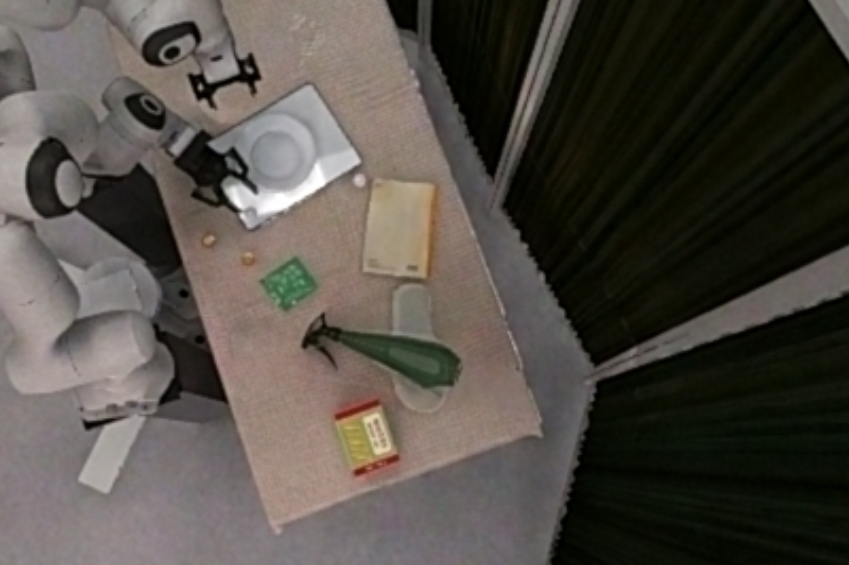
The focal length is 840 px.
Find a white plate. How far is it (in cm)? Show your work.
Location: (283, 160)
Edges: (263, 116), (294, 188)
Size in the image = sqrt((294 - 263)^2 + (188 - 116)^2) = 78 px
Actual size: about 17.8 cm
Depth = focal length * actual size / size in the image = 840 * 17.8 / 78 = 191.7 cm
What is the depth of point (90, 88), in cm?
266.2
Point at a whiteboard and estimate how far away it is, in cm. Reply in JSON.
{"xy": [321, 124], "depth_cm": 187.7}
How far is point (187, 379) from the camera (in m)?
1.870
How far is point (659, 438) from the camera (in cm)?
163.5
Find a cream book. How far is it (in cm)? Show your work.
Location: (389, 251)
Edges: (395, 276), (404, 183)
Size in the image = sqrt((404 - 395)^2 + (276 - 183)^2) = 93 px
Actual size: about 20.9 cm
Depth = focal length * actual size / size in the image = 840 * 20.9 / 93 = 188.8 cm
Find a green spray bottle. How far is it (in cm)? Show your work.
Location: (414, 364)
Edges: (358, 354), (462, 368)
Size in the image = sqrt((462 - 358)^2 + (368 - 354)^2) = 105 px
Actual size: about 22.4 cm
Depth = focal length * actual size / size in the image = 840 * 22.4 / 105 = 179.2 cm
